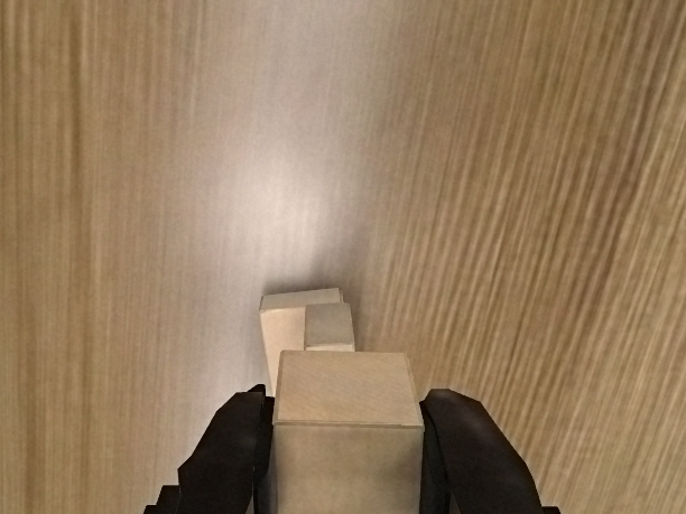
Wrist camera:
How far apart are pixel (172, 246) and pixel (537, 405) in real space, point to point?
roughly 14.9 centimetres

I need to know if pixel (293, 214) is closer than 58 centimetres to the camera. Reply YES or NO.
YES

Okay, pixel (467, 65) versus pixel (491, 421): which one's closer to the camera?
pixel (491, 421)

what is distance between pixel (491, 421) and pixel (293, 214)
roughly 12.0 centimetres

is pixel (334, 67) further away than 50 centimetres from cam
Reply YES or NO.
NO

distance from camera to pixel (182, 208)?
roughly 24.4 centimetres

